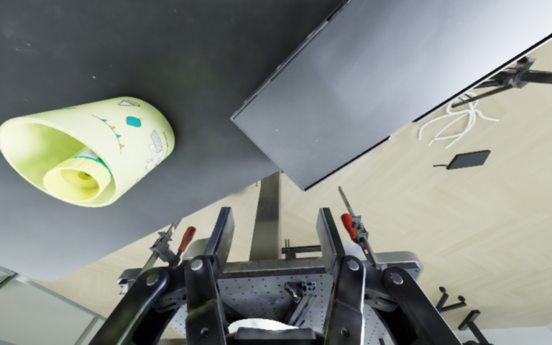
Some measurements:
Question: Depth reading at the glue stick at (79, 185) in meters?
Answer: 0.139

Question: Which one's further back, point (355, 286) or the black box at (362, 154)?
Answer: black box at (362, 154)

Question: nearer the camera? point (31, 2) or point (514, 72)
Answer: point (31, 2)

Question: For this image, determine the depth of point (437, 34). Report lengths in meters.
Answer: 0.107

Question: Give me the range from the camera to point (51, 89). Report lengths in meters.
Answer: 0.200

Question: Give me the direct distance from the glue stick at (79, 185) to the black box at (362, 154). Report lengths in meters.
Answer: 0.237

